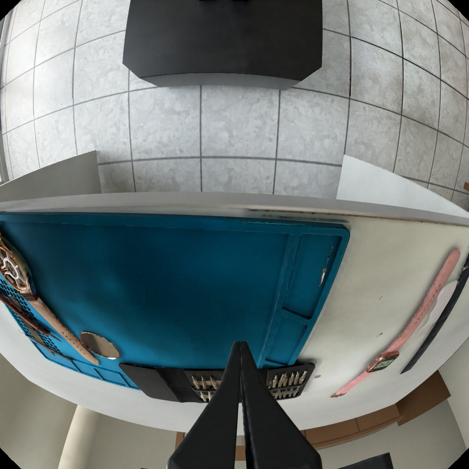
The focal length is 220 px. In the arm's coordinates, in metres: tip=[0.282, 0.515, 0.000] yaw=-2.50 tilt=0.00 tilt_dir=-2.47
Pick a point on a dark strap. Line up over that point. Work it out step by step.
Dark strap: at (462, 279)
Where the gripper would land: (239, 309)
Gap right in the picture ≈ 0.238 m
Gap up in the picture ≈ 0.002 m
Picture right, in the arm's axes = (cos(yaw), sin(yaw)) = (cos(-2.50), sin(-2.50)) = (-0.801, -0.598)
Picture up, in the arm's axes = (-sin(yaw), cos(yaw)) = (0.598, -0.801)
Move = gap right × picture right + gap up × picture up = 0.238 × (-0.801, -0.598) + 0.002 × (0.598, -0.801) = (-0.189, -0.144) m
Target = tip + move = (0.282, 0.515) + (-0.189, -0.144) = (0.093, 0.371) m
Length of the move = √((-0.189)² + (-0.144)²) = 0.238 m
Lined up before moving (within 0.02 m)? 0.238 ≥ 0.02, so no
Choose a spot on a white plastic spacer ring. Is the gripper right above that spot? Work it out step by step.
White plastic spacer ring: at (16, 266)
Where the gripper would land: (239, 309)
Gap right in the picture ≈ -0.185 m
Gap up in the picture ≈ 0.030 m
Picture right, in the arm's axes = (cos(yaw), sin(yaw)) = (cos(-2.50), sin(-2.50)) = (-0.801, -0.598)
Picture up, in the arm's axes = (-sin(yaw), cos(yaw)) = (0.598, -0.801)
Move = gap right × picture right + gap up × picture up = -0.185 × (-0.801, -0.598) + 0.030 × (0.598, -0.801) = (0.166, 0.087) m
Target = tip + move = (0.282, 0.515) + (0.166, 0.087) = (0.448, 0.602) m
Length of the move = √(0.166² + 0.087²) = 0.187 m
Lined up (within 0.02 m)? 0.187 ≥ 0.02, so no
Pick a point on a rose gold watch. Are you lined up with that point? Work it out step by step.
Rose gold watch: at (40, 306)
Where the gripper would land: (239, 309)
Gap right in the picture ≈ -0.185 m
Gap up in the picture ≈ -0.017 m
Picture right, in the arm's axes = (cos(yaw), sin(yaw)) = (cos(-2.50), sin(-2.50)) = (-0.801, -0.598)
Picture up, in the arm's axes = (-sin(yaw), cos(yaw)) = (0.598, -0.801)
Move = gap right × picture right + gap up × picture up = -0.185 × (-0.801, -0.598) + (-0.017) × (0.598, -0.801) = (0.138, 0.124) m
Target = tip + move = (0.282, 0.515) + (0.138, 0.124) = (0.420, 0.639) m
Length of the move = √(0.138² + 0.124²) = 0.186 m
Lined up (within 0.02 m)? 0.186 ≥ 0.02, so no
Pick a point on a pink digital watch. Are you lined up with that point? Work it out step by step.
Pink digital watch: at (385, 357)
Where the gripper would land: (239, 309)
Gap right in the picture ≈ 0.170 m
Gap up in the picture ≈ -0.100 m
Picture right, in the arm's axes = (cos(yaw), sin(yaw)) = (cos(-2.50), sin(-2.50)) = (-0.801, -0.598)
Picture up, in the arm's axes = (-sin(yaw), cos(yaw)) = (0.598, -0.801)
Move = gap right × picture right + gap up × picture up = 0.170 × (-0.801, -0.598) + (-0.100) × (0.598, -0.801) = (-0.196, -0.022) m
Target = tip + move = (0.282, 0.515) + (-0.196, -0.022) = (0.086, 0.493) m
Length of the move = √((-0.196)² + (-0.022)²) = 0.197 m
Lined up (within 0.02 m)? 0.197 ≥ 0.02, so no
